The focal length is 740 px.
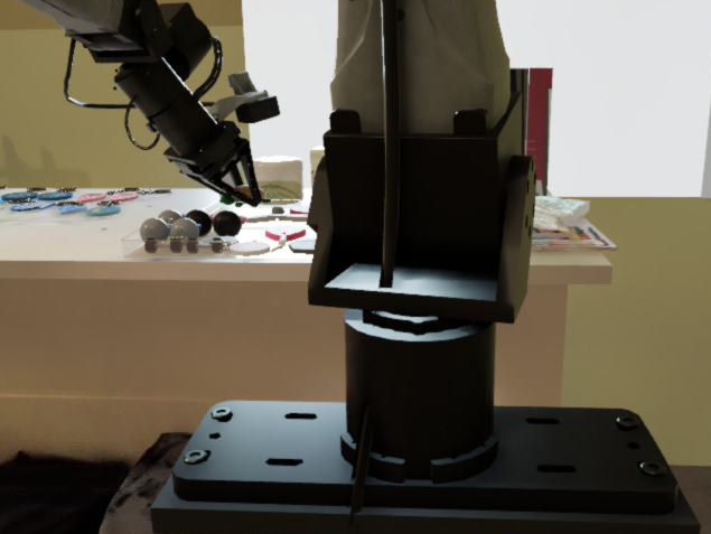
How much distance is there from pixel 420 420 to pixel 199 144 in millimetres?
613

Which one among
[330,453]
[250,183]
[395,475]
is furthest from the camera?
[250,183]

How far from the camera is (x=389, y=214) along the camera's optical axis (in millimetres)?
277

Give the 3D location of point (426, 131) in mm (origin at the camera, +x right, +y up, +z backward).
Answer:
(26, 49, -266)

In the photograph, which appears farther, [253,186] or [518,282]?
[253,186]

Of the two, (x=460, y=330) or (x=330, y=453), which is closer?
(x=460, y=330)

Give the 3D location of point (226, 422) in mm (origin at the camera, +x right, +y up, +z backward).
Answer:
(-58, -71, -338)

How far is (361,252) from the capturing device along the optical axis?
300mm

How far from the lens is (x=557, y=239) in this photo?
73.3 cm

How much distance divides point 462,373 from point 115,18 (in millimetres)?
576

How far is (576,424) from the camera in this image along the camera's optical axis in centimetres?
32.6

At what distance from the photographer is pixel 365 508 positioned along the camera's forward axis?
0.29 metres

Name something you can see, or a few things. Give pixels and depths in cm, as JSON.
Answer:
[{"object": "clear plastic bag", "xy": [551, 222], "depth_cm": 75.1}]

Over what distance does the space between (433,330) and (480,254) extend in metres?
0.03

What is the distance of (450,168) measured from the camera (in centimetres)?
26.5

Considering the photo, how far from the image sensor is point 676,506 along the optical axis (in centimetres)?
28.2

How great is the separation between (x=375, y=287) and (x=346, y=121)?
0.213 feet

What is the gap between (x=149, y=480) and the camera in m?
0.80
